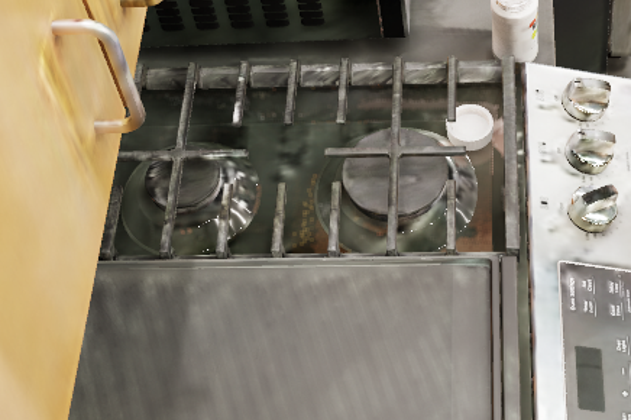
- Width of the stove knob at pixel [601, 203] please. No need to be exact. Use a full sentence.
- The span of the stove knob at pixel [601, 203] from edge to edge is 5 centimeters.
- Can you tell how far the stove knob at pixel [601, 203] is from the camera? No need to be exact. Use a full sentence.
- Relative to the camera, the stove knob at pixel [601, 203] sits at a depth of 136 centimeters.
